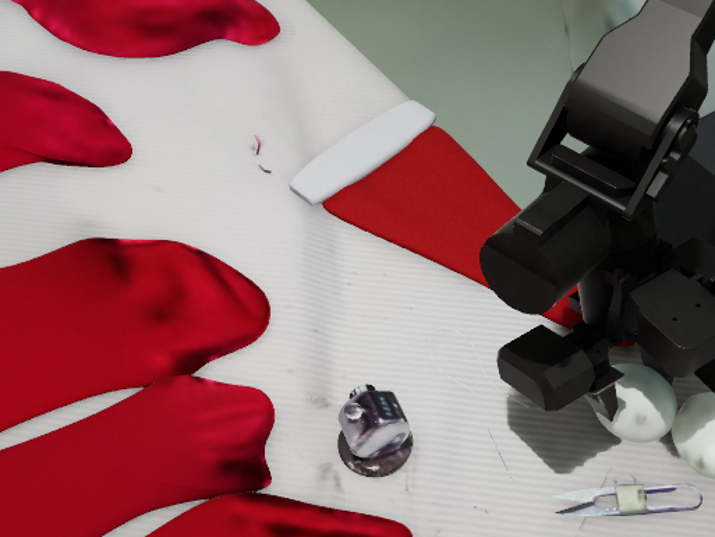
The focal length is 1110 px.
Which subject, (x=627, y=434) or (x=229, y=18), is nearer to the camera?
(x=627, y=434)

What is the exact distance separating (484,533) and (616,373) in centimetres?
14.7

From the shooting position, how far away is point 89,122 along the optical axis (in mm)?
1079

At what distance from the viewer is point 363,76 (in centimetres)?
111.6

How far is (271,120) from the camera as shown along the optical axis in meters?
1.078

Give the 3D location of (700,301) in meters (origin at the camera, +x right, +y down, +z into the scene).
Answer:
(0.221, 0.022, 0.717)

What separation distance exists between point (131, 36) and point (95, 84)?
0.066 meters

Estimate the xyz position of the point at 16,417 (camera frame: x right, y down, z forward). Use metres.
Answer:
(-0.266, 0.116, 0.859)

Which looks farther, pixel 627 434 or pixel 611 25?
pixel 611 25

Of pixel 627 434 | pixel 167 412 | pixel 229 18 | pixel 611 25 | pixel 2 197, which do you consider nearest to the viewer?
pixel 627 434

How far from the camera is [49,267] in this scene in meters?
0.952

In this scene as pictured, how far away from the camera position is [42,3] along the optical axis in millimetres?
1196

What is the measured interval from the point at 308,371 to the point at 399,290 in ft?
0.361

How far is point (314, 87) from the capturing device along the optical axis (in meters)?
1.108

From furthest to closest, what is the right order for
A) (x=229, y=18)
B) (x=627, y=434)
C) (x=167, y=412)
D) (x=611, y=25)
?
1. (x=611, y=25)
2. (x=229, y=18)
3. (x=167, y=412)
4. (x=627, y=434)

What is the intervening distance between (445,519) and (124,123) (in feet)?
1.721

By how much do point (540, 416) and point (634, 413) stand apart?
3.23 inches

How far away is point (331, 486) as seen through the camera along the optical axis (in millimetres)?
812

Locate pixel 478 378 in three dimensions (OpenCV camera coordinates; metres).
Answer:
(0.095, 0.086, 0.870)

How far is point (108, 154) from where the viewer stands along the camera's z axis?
104.9 cm

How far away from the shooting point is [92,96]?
43.88 inches

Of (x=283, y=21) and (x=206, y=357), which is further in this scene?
(x=283, y=21)

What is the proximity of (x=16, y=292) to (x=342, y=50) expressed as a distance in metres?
0.424
